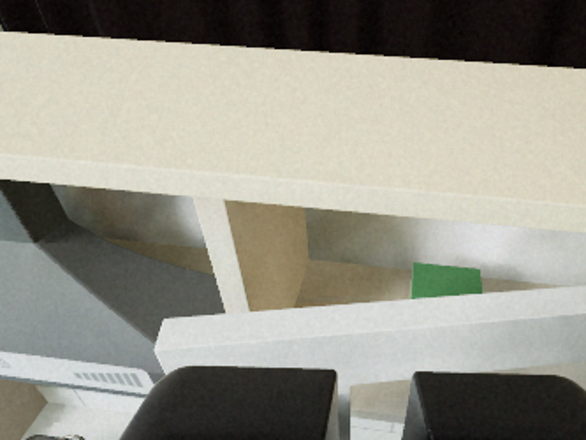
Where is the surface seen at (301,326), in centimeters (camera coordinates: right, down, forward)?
(0.3, 2.7, 10.9)

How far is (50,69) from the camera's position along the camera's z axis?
0.23 metres

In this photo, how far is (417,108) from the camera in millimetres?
173

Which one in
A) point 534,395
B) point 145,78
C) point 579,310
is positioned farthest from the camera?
point 145,78

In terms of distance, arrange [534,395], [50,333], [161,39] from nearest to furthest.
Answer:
1. [534,395]
2. [50,333]
3. [161,39]

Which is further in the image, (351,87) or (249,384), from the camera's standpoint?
(351,87)

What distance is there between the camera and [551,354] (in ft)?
0.37

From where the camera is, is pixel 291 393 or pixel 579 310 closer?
pixel 291 393

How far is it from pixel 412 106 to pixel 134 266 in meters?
0.17

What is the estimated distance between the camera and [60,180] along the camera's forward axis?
6.43 inches

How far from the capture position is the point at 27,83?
0.699 ft

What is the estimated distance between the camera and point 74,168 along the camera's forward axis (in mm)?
158

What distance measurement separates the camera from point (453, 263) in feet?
0.90

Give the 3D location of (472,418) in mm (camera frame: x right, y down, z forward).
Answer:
(18, 20, 40)

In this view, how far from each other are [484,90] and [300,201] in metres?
0.11

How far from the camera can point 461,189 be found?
12.7 centimetres

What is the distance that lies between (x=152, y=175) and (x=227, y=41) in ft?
3.08

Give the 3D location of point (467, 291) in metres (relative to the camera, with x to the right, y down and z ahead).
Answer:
(0.094, 0.038, 0.220)

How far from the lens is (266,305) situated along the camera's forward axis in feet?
0.71

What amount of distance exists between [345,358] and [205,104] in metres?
0.12

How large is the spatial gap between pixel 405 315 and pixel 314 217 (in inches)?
6.91

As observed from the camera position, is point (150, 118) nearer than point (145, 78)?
Yes

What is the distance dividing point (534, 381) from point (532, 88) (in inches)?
7.01
